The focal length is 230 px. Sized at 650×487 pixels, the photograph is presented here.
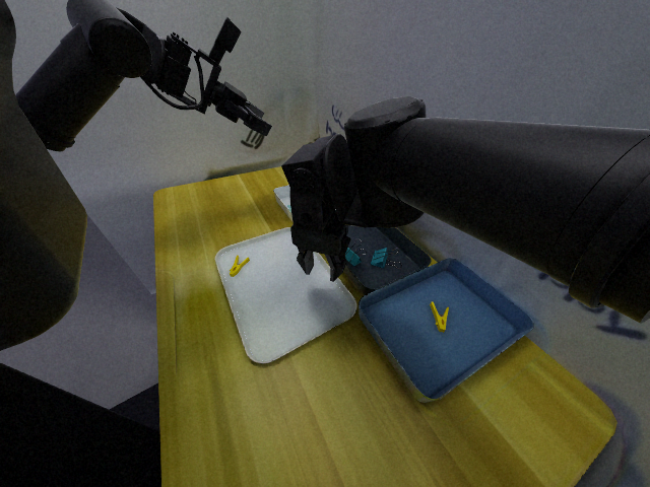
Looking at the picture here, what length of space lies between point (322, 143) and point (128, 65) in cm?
36.9

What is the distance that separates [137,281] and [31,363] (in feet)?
1.667

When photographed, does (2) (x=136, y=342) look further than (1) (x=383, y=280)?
Yes

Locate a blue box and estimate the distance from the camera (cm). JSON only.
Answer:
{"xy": [421, 362], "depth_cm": 39.4}

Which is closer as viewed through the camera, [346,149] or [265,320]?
[346,149]

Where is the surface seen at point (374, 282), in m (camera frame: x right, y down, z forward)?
(0.109, 0.087, 0.516)

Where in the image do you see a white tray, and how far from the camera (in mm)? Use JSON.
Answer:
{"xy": [275, 291], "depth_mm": 489}

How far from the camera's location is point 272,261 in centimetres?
55.2

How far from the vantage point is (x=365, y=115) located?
0.724 feet

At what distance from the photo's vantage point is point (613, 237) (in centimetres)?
8.6

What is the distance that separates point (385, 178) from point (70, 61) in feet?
1.653

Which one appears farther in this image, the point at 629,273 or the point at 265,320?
the point at 265,320

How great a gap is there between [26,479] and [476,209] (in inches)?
21.51

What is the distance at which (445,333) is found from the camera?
43.4 cm

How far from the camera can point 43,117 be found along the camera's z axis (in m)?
0.362

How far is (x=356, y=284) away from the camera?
48.9 centimetres

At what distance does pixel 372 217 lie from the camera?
27.3 cm

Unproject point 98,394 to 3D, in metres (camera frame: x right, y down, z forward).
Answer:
(-0.947, 0.629, 0.971)

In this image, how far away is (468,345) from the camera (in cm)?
41.8
